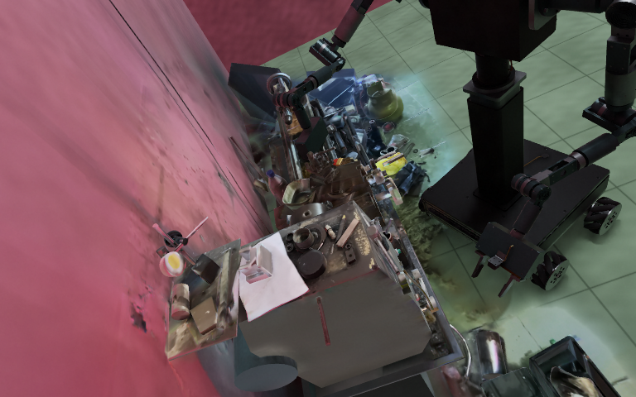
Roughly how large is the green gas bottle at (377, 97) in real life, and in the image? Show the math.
Physical span ≈ 32.7 cm
Edge pixels: (370, 75), (384, 118)
Span in pixels = √((384 − 370)² + (118 − 75)²) = 45 px
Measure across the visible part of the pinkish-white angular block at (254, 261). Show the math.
Physical span ≈ 8.1 cm
Edge pixels: (250, 246), (261, 280)
Span in pixels = √((261 − 250)² + (280 − 246)²) = 36 px
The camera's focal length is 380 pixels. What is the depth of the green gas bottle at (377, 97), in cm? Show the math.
Depth = focal length × physical span / span in pixels = 380 × 32.7 / 45 = 276.1 cm
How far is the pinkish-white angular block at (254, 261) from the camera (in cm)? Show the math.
Depth = focal length × physical span / span in pixels = 380 × 8.1 / 36 = 85.5 cm
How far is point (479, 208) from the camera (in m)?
1.71
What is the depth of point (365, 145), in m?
2.59
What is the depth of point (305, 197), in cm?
136.6
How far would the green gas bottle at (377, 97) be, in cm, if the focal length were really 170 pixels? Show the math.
Depth = focal length × physical span / span in pixels = 170 × 32.7 / 45 = 123.5 cm
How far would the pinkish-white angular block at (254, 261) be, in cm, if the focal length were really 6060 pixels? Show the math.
Depth = focal length × physical span / span in pixels = 6060 × 8.1 / 36 = 1363.5 cm
